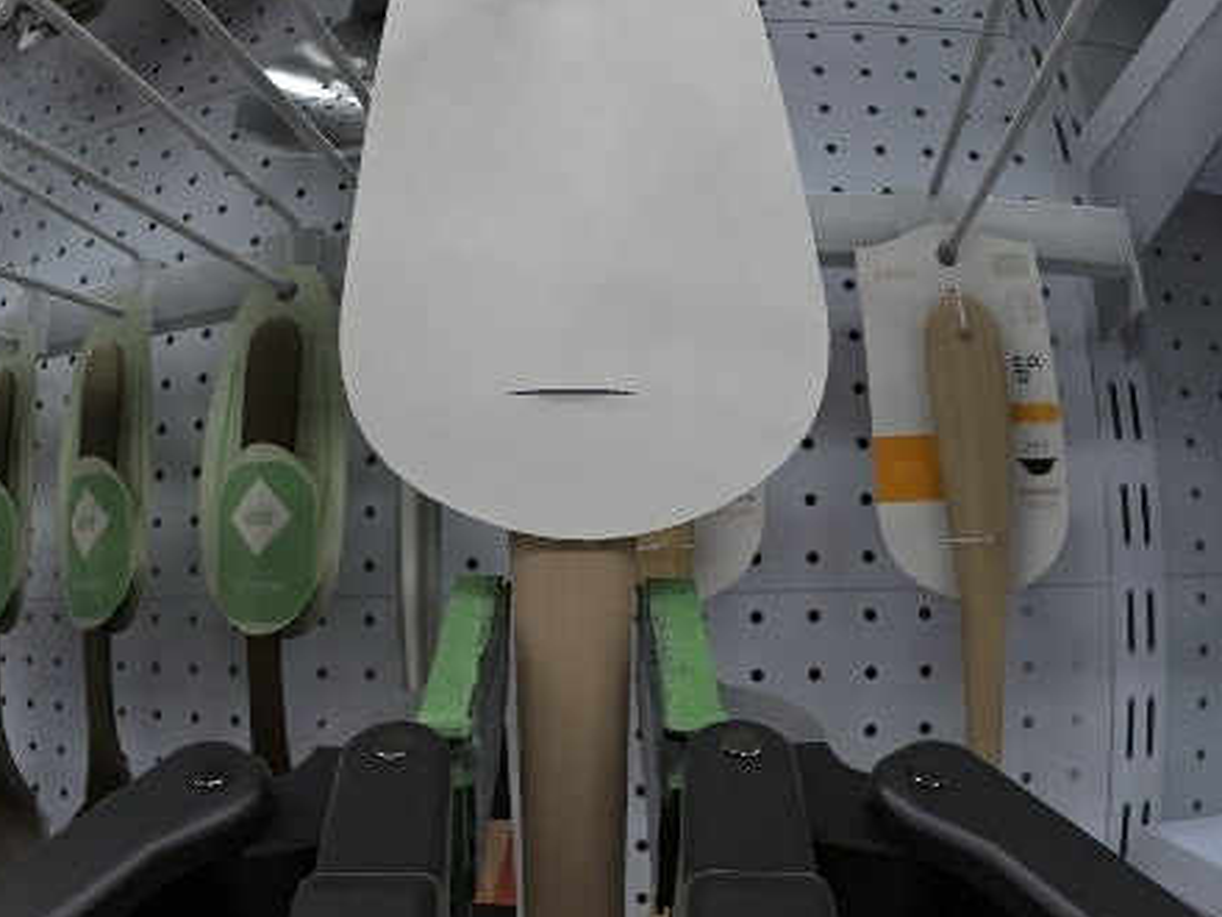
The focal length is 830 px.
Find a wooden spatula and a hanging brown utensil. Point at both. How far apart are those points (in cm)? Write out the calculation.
Wooden spatula: pixel (637, 284), depth ≈ 12.1 cm
Hanging brown utensil: pixel (262, 401), depth ≈ 31.9 cm
Difference in the image plane ≈ 14.3 cm
Depth difference = 31.9 - 12.1 = 19.8 cm
Total distance = sqrt(difference in the image plane^2 + depth difference^2) = sqrt(14.3^2 + 19.8^2) = 24.4 cm
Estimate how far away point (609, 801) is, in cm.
10.7
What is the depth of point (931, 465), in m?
0.289
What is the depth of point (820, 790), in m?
0.083
